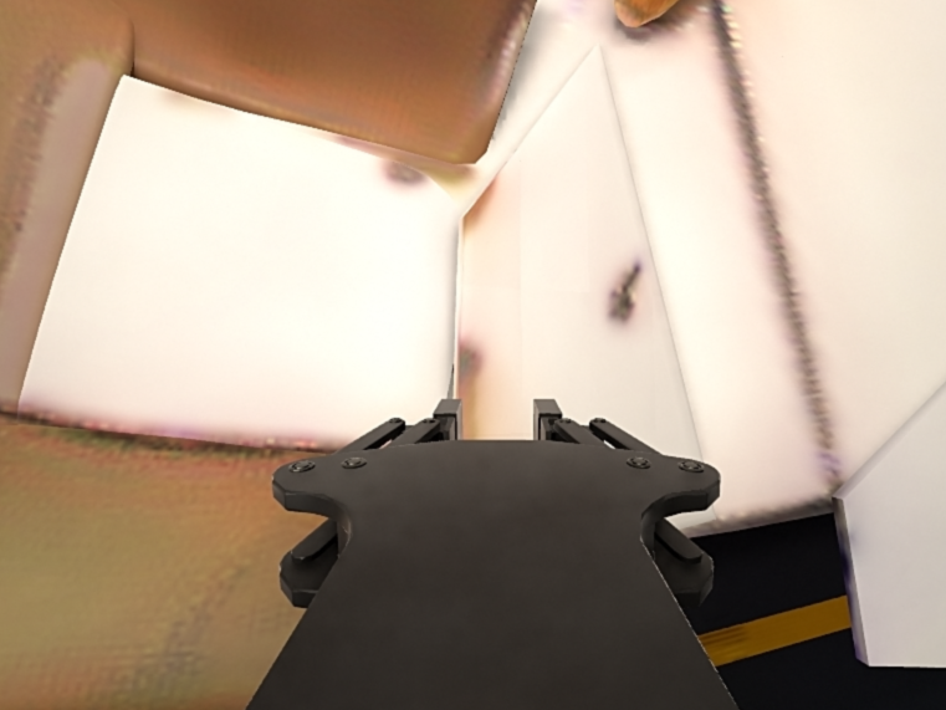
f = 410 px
Operator: In which lateral direction, left or right, does the spot at pixel (157,209) sit relative to the gripper?
Robot: left
Operator: Give the depth of the spot at pixel (184,5) relative to the camera.
Robot: 25.1 cm
Operator: Please report the distance between the fingertips and the spot at pixel (177,161).
Robot: 25.7 cm
Operator: is the spot at pixel (184,5) more right than the gripper fingers
Return a boolean.
Robot: false
Operator: I need the approach-axis distance from the fingertips to the spot at pixel (157,209).
Robot: 10.0 cm
